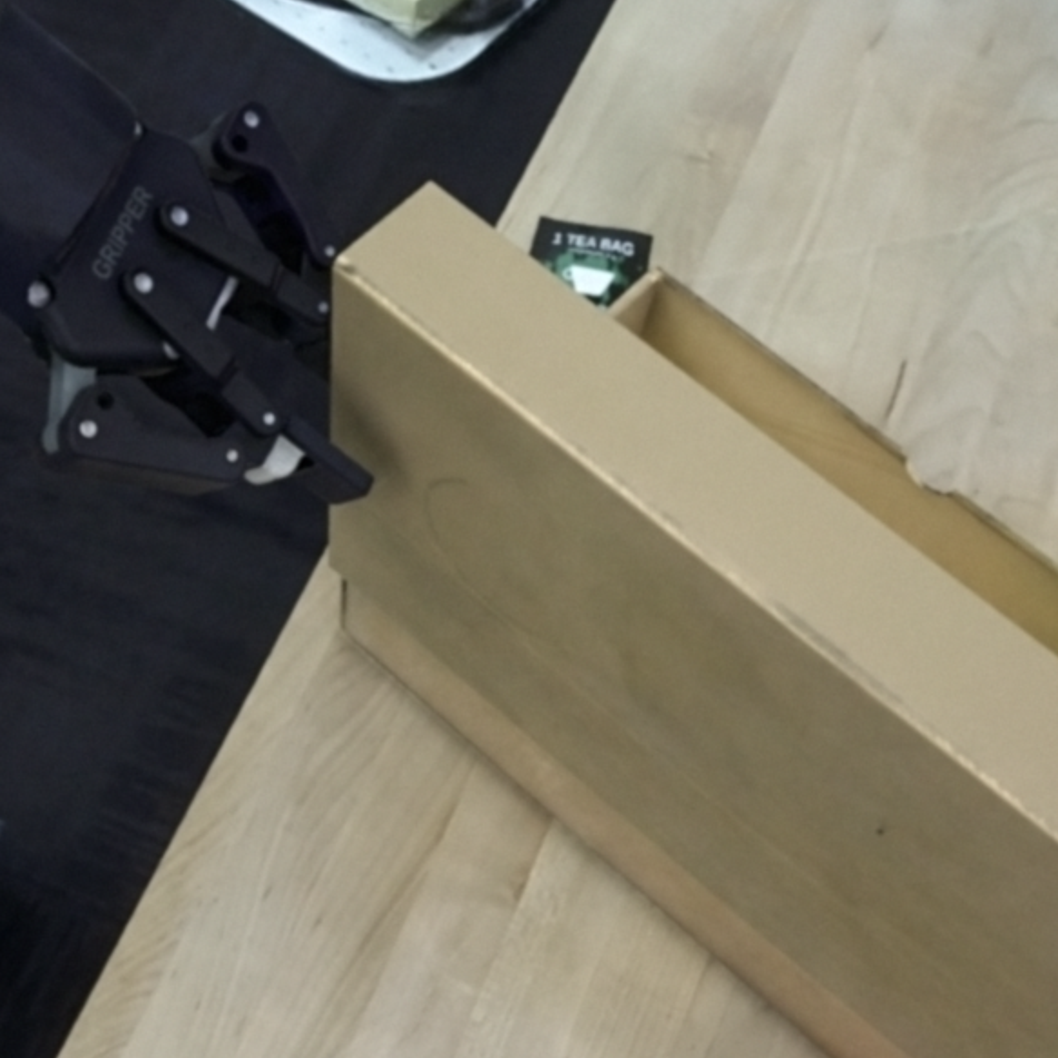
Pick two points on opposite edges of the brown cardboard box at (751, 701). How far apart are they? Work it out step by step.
Real size ~ 22.7 cm
Endpoints: (621, 876), (918, 477)
Size in pixels = sqrt((918 - 621)**2 + (876 - 477)**2) = 497 px
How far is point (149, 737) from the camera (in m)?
1.611
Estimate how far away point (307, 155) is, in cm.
194.9
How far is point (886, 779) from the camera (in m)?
0.430
